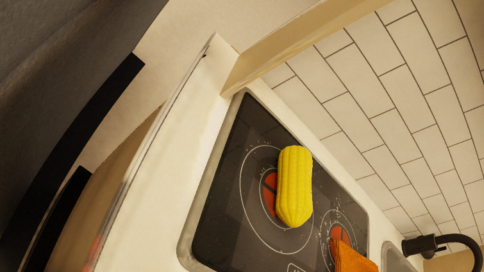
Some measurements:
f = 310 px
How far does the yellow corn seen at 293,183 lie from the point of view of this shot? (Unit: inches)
approx. 10.5 inches
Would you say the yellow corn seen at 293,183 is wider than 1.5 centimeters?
yes
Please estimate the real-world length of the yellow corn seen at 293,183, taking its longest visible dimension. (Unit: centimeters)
approx. 7.7 centimeters
